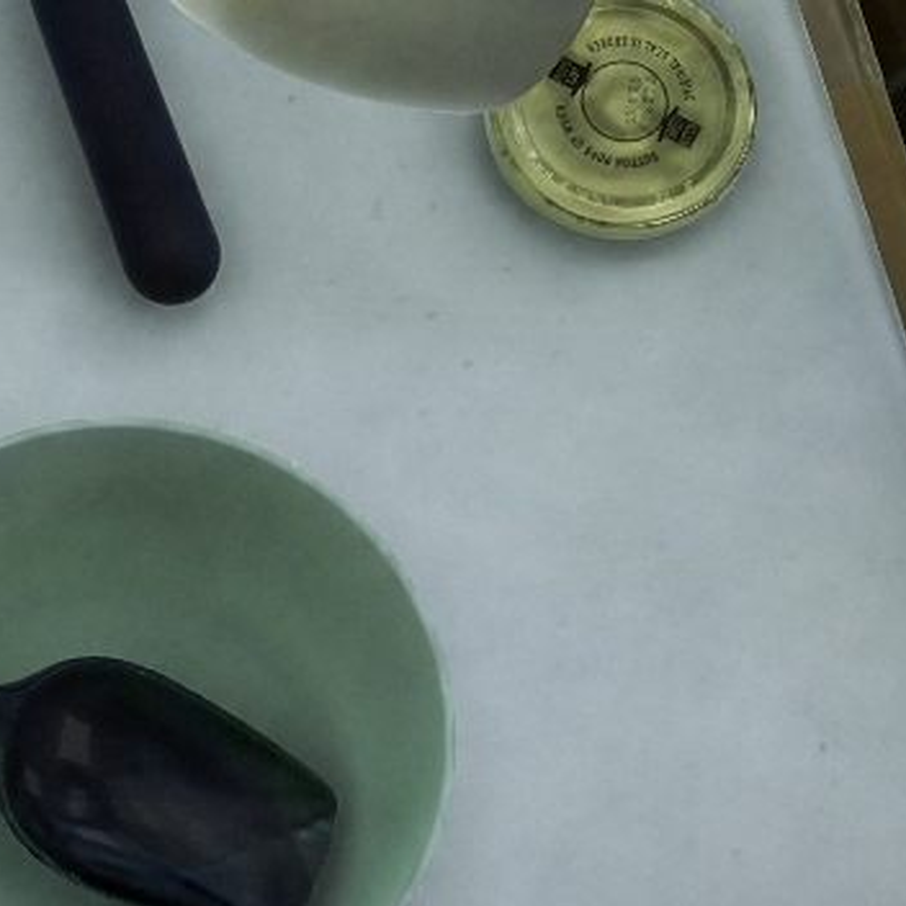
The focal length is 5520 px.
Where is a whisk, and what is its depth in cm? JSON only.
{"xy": [176, 222], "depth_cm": 132.0}
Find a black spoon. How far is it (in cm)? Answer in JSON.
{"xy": [232, 860], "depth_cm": 128.0}
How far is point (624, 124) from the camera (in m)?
1.346
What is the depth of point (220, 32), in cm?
114.7
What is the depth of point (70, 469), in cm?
127.0
